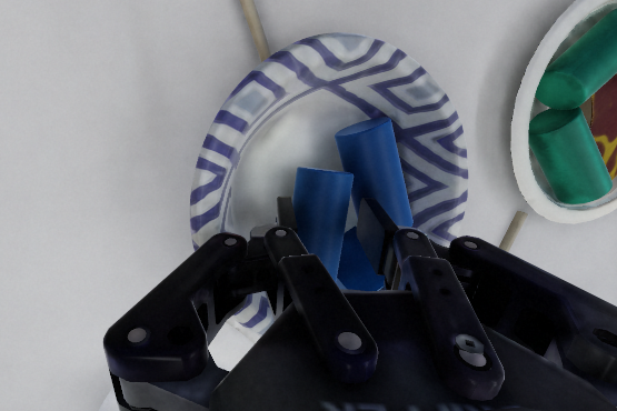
**The green block located at 586,76: left or right of the hand?**
right

**Give the straight-line distance between the green cylinder located at 577,172 and the tool tip.**
About 170 millimetres.

